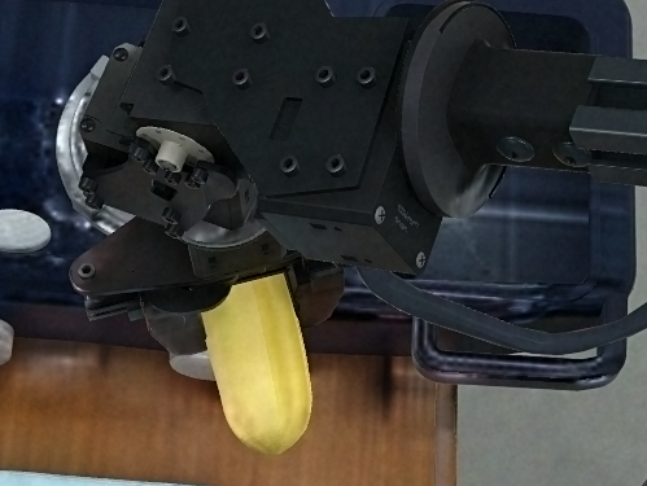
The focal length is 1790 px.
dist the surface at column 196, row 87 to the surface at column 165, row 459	27.4 cm
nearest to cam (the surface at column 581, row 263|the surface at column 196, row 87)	The surface at column 196, row 87
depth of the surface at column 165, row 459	66.7 cm
